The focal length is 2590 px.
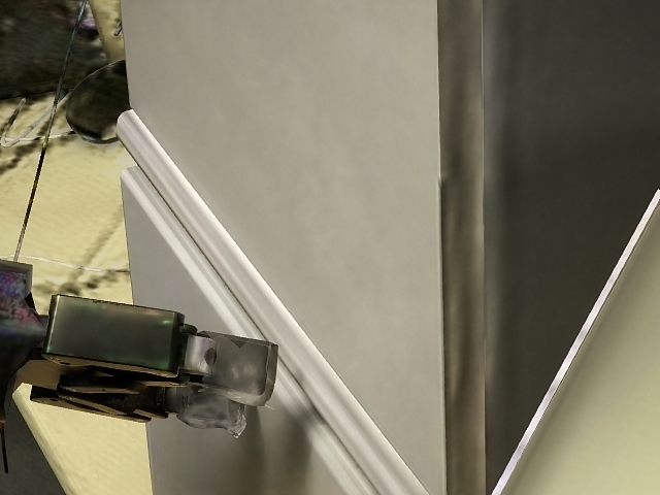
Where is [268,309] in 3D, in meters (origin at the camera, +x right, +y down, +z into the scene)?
(-0.028, 0.029, 1.197)

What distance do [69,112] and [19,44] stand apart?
0.158 meters

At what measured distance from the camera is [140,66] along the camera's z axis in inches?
51.67

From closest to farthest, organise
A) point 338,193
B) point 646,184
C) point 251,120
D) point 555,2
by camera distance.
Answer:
point 555,2 < point 646,184 < point 338,193 < point 251,120

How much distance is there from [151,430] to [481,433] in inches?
17.42

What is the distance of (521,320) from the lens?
102.3cm

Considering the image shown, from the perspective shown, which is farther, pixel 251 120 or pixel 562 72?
pixel 251 120

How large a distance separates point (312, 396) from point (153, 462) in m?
0.333

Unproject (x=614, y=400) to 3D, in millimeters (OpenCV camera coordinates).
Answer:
(45, 24, 412)

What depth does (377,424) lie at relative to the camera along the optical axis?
1.110 meters

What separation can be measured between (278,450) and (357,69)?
26.4cm

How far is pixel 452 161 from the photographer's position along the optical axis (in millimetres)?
968

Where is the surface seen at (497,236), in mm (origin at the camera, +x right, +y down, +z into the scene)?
(64, -4, 996)

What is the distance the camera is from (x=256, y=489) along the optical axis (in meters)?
1.279

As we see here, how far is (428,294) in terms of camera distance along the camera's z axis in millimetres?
1013

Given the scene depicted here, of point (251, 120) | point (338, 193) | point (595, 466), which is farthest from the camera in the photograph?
point (251, 120)

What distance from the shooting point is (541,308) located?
1.024 m

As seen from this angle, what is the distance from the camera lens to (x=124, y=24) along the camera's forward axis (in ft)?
4.333

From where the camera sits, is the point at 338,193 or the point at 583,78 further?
the point at 338,193

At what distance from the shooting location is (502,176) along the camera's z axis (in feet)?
3.222

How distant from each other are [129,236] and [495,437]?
0.389 metres

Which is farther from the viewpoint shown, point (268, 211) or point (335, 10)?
point (268, 211)

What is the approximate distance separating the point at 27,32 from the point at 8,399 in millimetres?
1418
